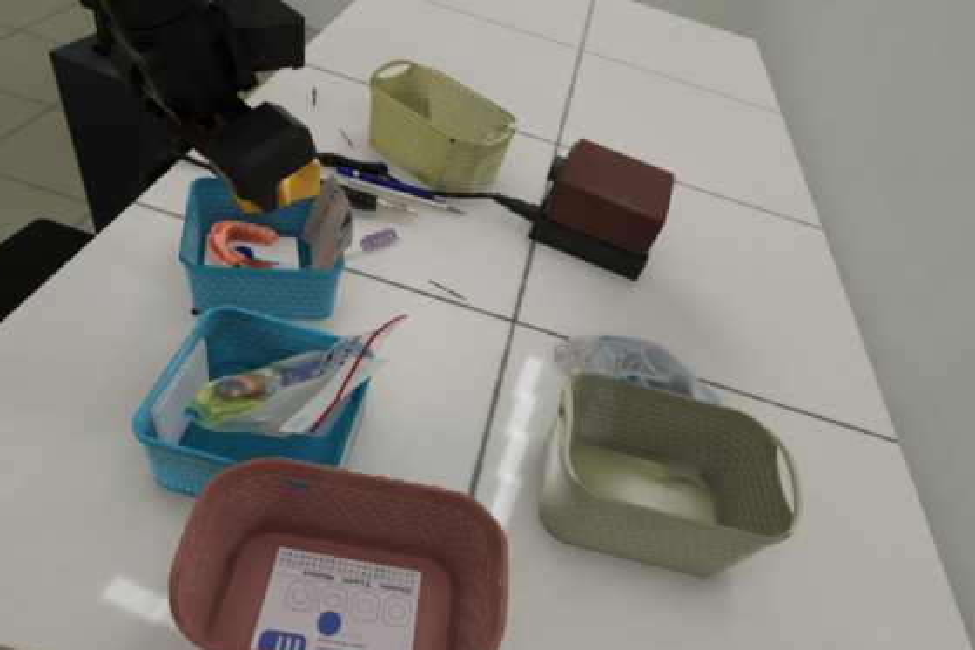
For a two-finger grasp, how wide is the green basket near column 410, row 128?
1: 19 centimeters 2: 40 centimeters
1: 19 centimeters
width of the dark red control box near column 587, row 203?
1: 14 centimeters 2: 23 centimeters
1: 14 centimeters
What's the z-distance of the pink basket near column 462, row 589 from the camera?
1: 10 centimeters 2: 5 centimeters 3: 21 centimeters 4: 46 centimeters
4: 46 centimeters
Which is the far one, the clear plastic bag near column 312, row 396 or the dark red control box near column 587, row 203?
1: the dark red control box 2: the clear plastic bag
1: the dark red control box
